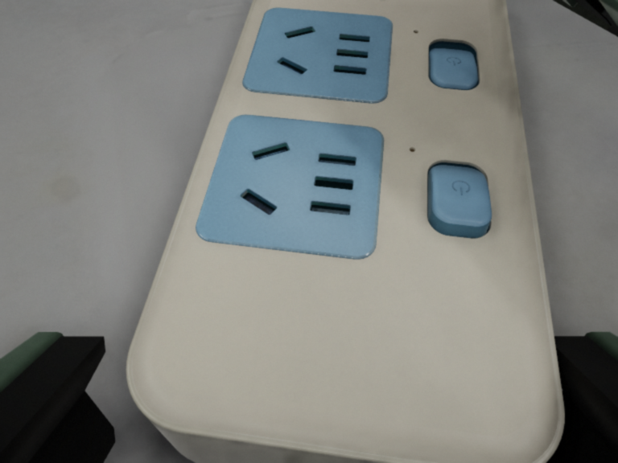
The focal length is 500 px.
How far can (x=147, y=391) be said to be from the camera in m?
0.078

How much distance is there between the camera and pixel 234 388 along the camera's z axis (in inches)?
3.04

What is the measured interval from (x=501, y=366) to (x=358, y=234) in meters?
0.033

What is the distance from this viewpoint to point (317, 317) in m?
0.084

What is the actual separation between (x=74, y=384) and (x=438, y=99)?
0.093 m

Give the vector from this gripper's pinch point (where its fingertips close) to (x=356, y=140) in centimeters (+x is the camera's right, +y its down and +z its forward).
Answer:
(0.7, -4.5, 0.3)

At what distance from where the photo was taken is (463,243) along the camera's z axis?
0.092 meters

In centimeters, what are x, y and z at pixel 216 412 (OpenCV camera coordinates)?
(-1.4, 2.7, 7.6)

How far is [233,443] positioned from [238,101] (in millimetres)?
72

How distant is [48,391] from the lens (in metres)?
0.070

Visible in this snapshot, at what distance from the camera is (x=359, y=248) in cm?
9.1

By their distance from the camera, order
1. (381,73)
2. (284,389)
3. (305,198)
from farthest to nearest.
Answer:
(381,73) > (305,198) > (284,389)

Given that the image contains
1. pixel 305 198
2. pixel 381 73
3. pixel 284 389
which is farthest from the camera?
pixel 381 73

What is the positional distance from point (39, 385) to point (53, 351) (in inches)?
0.42

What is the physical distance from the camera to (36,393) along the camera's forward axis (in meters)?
0.070

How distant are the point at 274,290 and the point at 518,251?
0.148ft

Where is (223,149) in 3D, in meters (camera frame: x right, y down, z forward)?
(-0.018, -0.017, 0.105)

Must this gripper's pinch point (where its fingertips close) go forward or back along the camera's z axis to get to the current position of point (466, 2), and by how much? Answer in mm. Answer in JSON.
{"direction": "forward", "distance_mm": 32}

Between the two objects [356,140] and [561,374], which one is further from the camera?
[356,140]

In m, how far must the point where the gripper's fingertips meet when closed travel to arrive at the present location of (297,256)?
0.025

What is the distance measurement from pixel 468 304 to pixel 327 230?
2.8 cm

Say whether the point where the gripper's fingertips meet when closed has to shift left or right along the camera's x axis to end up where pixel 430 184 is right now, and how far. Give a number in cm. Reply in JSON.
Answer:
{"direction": "right", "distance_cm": 2.1}

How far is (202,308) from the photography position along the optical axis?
0.279 ft

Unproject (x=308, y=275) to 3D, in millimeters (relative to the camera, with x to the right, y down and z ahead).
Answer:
(0, 8, 89)

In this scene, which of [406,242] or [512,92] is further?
[512,92]

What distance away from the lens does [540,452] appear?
73mm

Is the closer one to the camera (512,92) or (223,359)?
(223,359)
